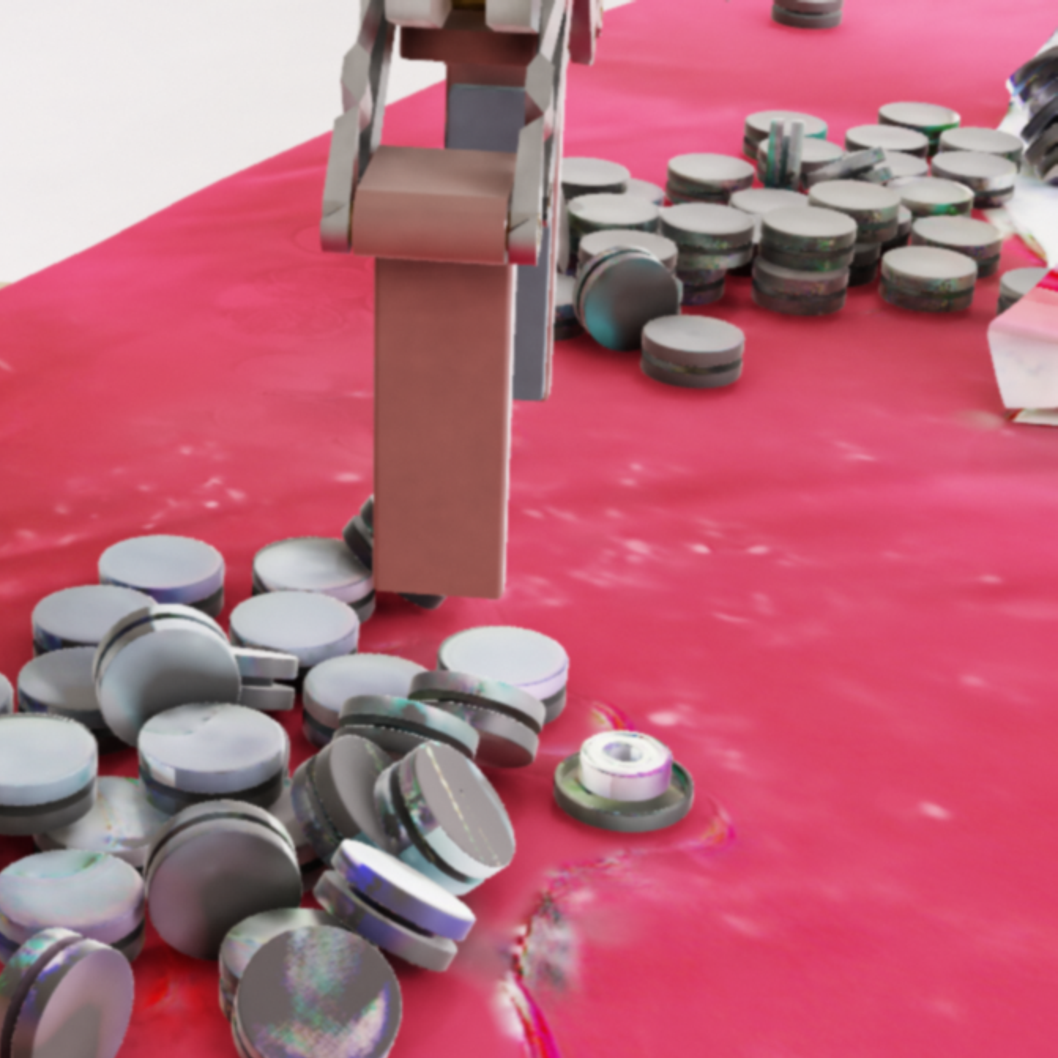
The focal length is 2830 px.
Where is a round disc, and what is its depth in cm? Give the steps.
Location: (623, 762)
Edge pixels: (553, 782), (693, 782)
Apparent size = 693 - 553 = 140 px
Actual size ≈ 3.4 cm
Distance from the camera = focal length * actual size / apparent size = 2830 * 3.4 / 140 = 68.7 cm
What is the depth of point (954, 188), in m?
1.066
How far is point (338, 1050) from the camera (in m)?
0.558
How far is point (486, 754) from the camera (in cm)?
67.7
